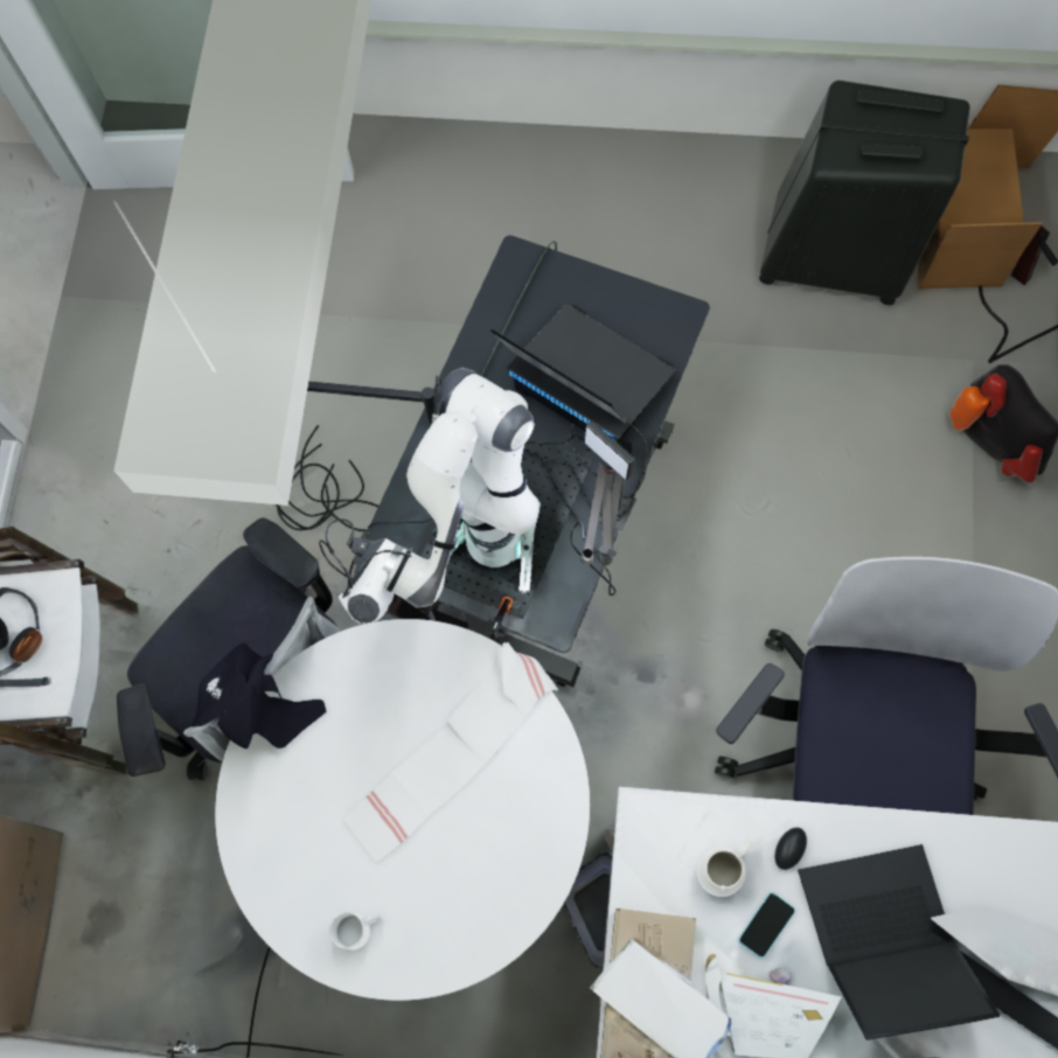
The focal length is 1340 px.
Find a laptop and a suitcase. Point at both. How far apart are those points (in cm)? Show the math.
Laptop: at (871, 955), depth ≈ 306.1 cm
Suitcase: at (878, 167), depth ≈ 383.4 cm
Offset across the image ≈ 202.2 cm
Depth offset = 383.4 - 306.1 = 77.3 cm
Total distance = √(offset across the image² + depth offset²) = √(202.2² + 77.3²) = 216.5 cm
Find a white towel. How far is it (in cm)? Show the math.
Pixel: (470, 728)
Edge pixels: (359, 840), (537, 660)
Span in pixels = √((537 - 359)² + (840 - 660)²) = 253 px
Real span ≈ 61.4 cm
Distance from the camera = focal length × real span / span in pixels = 1340 × 61.4 / 253 = 325.2 cm
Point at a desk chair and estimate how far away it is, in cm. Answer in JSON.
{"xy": [872, 668], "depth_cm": 353.3}
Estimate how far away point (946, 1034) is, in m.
3.009
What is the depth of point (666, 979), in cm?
299.8
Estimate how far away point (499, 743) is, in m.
3.277
